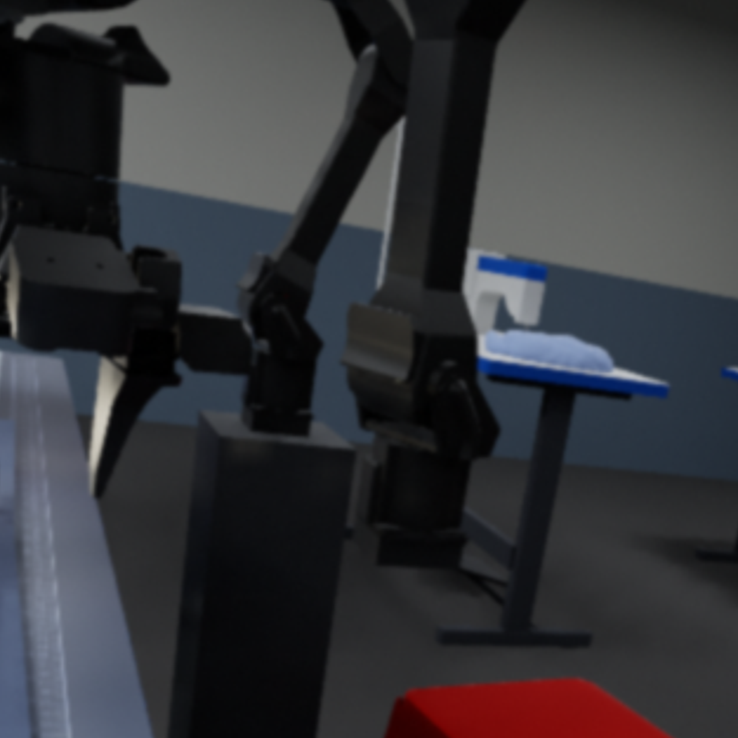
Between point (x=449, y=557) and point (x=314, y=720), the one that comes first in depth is point (x=449, y=557).
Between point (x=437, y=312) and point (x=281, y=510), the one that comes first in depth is point (x=437, y=312).
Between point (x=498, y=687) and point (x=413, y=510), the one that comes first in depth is point (x=413, y=510).
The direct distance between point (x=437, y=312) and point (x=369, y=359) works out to 54 mm.
